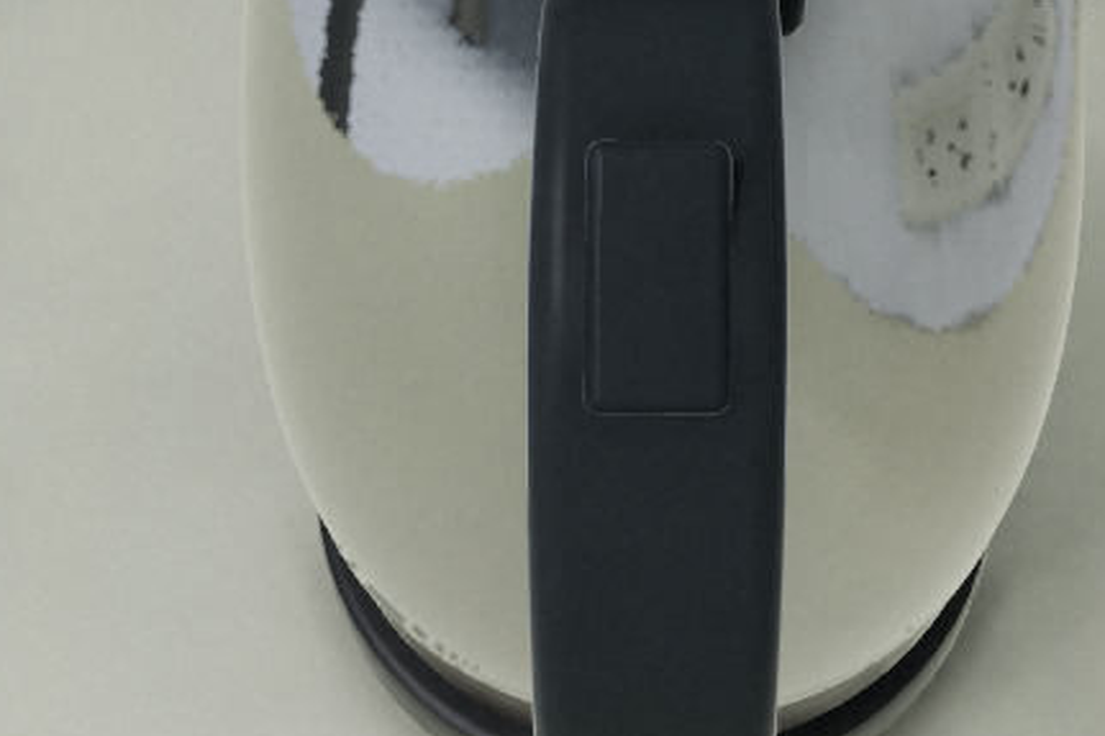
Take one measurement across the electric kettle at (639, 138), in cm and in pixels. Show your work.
True size ~ 12.6 cm
Edges: (241, 138), (1083, 138)
Size in pixels = 1083 - 241 = 842 px
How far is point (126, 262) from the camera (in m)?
0.424
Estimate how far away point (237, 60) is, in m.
0.470
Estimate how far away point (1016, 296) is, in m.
0.245
